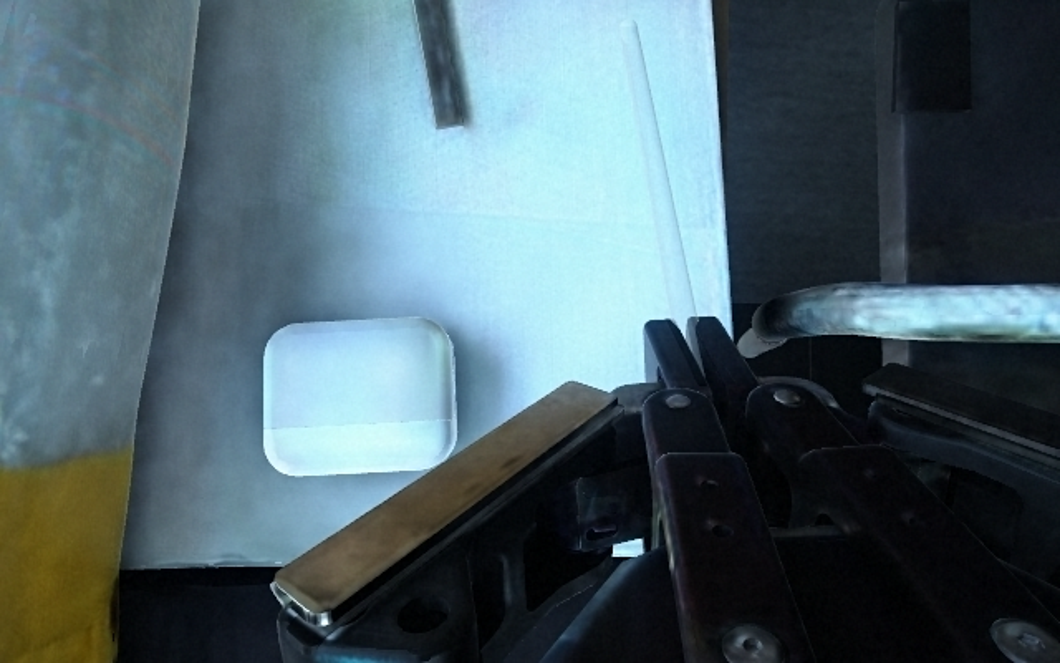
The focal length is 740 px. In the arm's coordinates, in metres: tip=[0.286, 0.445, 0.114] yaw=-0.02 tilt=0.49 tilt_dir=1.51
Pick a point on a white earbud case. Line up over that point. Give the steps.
White earbud case: at (371, 382)
Going straight down, the gripper lands at: (637, 367)
Offset right in the image ≈ -0.078 m
Offset up in the image ≈ -0.003 m
Image right, in the arm's axes = (cos(yaw), sin(yaw)) = (cos(-0.02), sin(-0.02)) = (1.000, -0.020)
Image up, in the arm's axes = (-sin(yaw), cos(yaw)) = (0.020, 1.000)
Move = offset right × image right + offset up × image up = -0.078 × (1.000, -0.020) + (-0.003) × (0.020, 1.000) = (-0.078, -0.001) m
Target = tip + move = (0.286, 0.445) + (-0.078, -0.001) = (0.208, 0.444) m
Distance to move = √((-0.078)² + (-0.001)²) = 0.078 m
Lined up before moving (within 0.02 m)? 0.078 ≥ 0.02, so no
